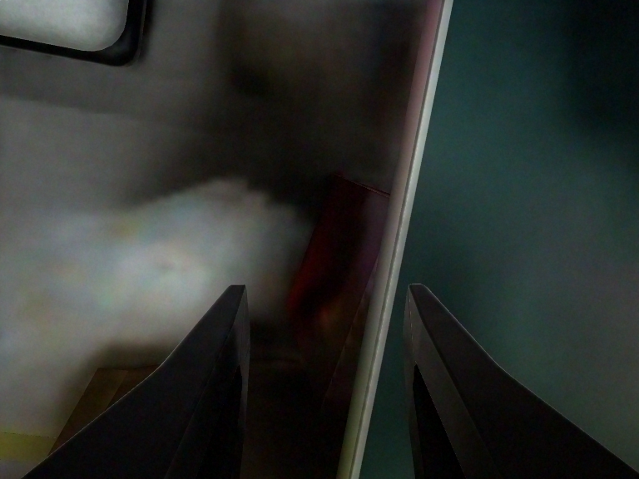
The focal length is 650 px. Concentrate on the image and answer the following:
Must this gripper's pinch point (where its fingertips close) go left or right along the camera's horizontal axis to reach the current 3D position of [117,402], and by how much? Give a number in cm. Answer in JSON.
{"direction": "left", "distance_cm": 2.6}

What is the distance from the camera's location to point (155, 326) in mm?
900

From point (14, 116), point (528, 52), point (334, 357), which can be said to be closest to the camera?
point (528, 52)

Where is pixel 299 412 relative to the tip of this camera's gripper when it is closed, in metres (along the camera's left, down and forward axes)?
(0.025, 0.190, 0.635)

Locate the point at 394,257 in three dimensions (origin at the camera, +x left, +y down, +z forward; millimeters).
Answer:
(-22, 5, 187)

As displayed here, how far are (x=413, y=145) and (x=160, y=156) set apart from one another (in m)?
0.724

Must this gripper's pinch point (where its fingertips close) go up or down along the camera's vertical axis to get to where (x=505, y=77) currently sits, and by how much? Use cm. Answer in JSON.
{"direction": "up", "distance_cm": 5.9}

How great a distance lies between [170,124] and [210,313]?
793 mm

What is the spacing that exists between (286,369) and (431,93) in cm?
75.3

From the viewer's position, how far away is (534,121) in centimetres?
18.6

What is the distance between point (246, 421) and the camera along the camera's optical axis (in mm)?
712

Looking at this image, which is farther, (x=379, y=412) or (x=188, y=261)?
(x=188, y=261)

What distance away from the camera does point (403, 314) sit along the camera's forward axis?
19.1 cm

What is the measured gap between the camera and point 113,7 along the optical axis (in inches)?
25.95

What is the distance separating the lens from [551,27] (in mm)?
182

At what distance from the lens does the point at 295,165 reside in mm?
888

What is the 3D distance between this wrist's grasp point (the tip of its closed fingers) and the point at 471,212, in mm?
81

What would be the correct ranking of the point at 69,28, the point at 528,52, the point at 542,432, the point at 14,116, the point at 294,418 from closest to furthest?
1. the point at 542,432
2. the point at 528,52
3. the point at 69,28
4. the point at 294,418
5. the point at 14,116

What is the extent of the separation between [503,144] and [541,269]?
40 mm

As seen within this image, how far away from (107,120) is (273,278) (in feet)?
1.002

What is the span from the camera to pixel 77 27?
2.127 feet

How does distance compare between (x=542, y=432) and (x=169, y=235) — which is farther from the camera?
(x=169, y=235)

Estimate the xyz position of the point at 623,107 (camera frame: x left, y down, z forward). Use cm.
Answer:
(-8.9, -3.8, 18.9)

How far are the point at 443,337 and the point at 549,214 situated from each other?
11.0cm

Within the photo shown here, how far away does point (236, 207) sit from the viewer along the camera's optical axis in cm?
88.7

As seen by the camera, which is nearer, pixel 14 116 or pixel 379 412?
pixel 379 412

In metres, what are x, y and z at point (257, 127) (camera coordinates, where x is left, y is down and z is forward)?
(0.084, -0.151, 0.873)
